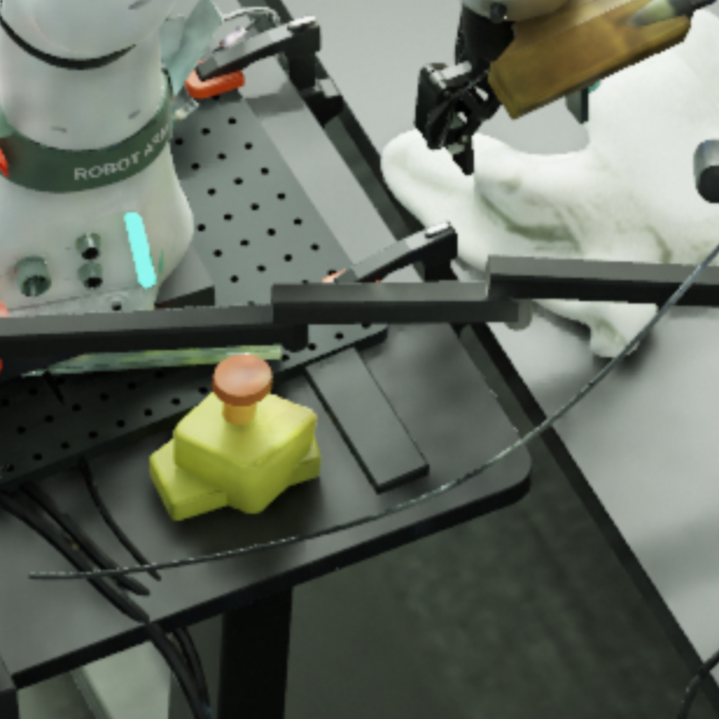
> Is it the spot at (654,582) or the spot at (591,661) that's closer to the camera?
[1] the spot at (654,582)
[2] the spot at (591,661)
1
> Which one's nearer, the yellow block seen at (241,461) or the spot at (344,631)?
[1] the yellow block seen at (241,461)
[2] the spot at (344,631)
1
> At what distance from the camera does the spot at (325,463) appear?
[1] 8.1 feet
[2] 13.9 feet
2
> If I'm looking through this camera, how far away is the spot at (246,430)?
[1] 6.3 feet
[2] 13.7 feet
2
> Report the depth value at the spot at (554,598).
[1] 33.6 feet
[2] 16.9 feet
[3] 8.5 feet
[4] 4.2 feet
2
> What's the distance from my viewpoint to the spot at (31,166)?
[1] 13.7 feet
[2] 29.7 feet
1
